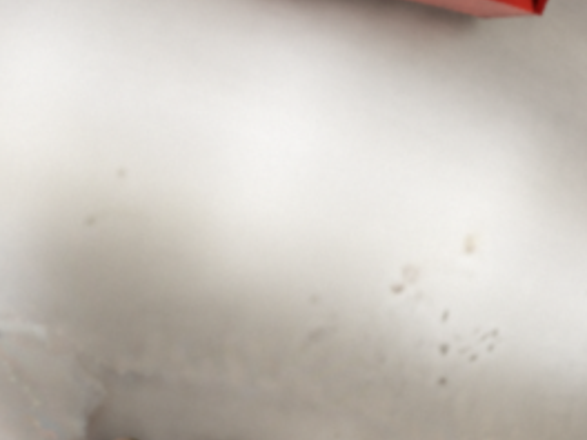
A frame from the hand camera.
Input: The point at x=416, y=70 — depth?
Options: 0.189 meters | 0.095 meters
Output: 0.189 meters
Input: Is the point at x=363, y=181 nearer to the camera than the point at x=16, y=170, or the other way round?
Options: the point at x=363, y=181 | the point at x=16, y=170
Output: the point at x=16, y=170
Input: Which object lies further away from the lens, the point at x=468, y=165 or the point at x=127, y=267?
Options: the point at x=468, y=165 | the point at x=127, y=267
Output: the point at x=468, y=165
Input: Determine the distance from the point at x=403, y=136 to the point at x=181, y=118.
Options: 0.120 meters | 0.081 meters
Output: 0.081 meters
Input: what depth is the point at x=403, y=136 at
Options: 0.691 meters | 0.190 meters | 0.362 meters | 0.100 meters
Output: 0.190 meters
